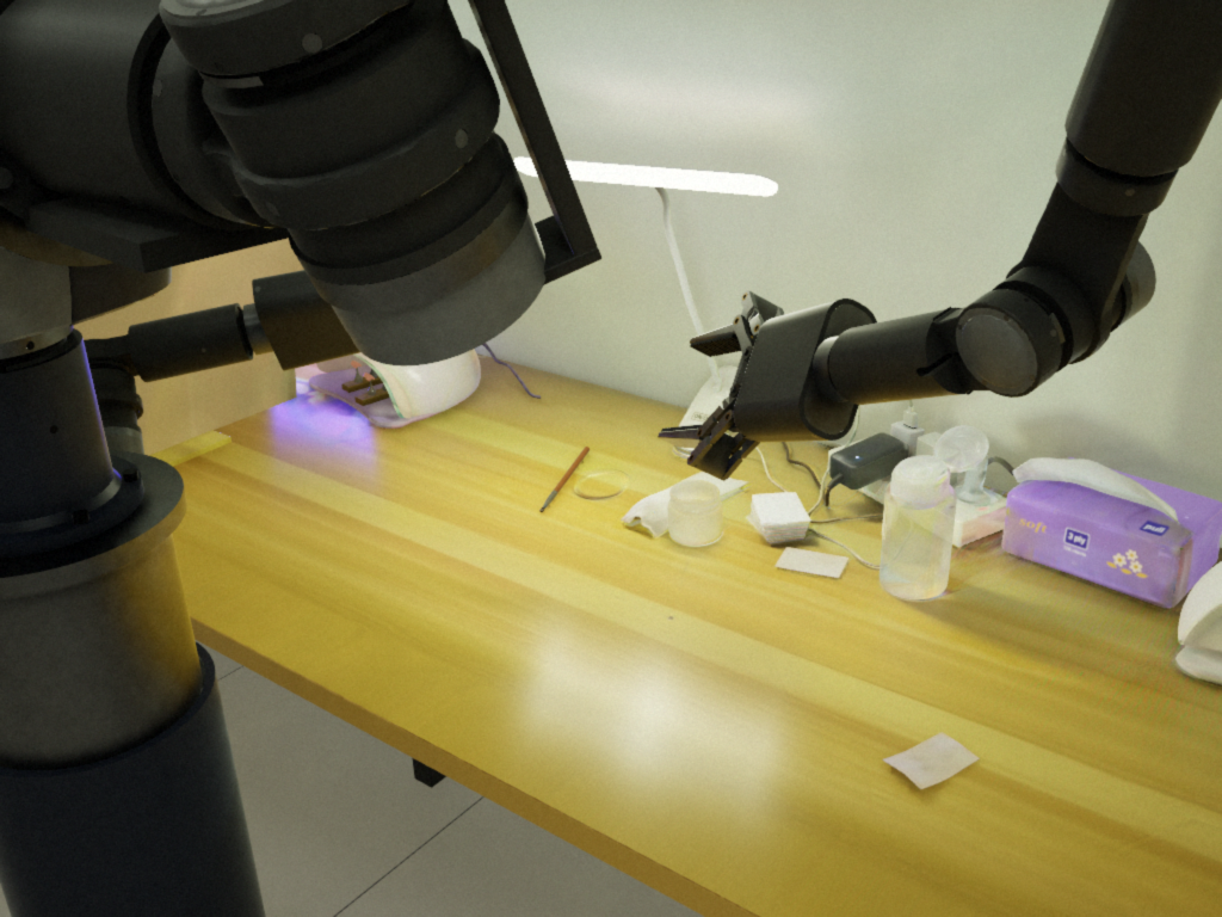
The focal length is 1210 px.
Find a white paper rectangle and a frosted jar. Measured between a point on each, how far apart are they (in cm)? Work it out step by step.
White paper rectangle: pixel (942, 754), depth ≈ 85.3 cm
Frosted jar: pixel (687, 517), depth ≈ 112.0 cm
Difference across the image ≈ 22.3 cm
Depth difference = 112.0 − 85.3 = 26.7 cm
Distance = √(difference across the image² + depth difference²) = √(22.3² + 26.7²) = 34.8 cm
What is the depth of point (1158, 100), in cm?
51.6
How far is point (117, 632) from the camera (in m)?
0.798
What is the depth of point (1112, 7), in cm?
51.3
